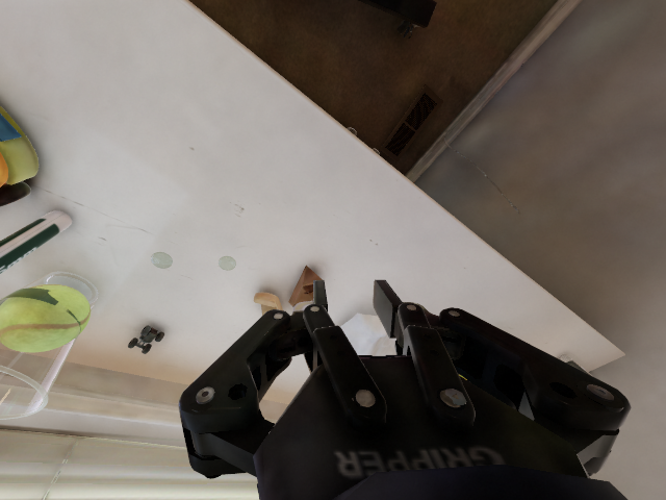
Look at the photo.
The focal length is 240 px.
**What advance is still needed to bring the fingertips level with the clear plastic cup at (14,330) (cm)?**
Approx. 0.8 cm

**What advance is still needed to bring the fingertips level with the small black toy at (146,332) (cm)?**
Approx. 10.4 cm

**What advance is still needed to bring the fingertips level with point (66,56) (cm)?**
Approx. 3.6 cm

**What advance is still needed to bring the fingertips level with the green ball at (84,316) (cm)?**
Approx. 6.0 cm

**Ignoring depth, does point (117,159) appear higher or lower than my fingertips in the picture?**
Higher

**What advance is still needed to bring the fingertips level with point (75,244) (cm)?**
Approx. 7.5 cm

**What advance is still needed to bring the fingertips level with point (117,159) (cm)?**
Approx. 5.7 cm

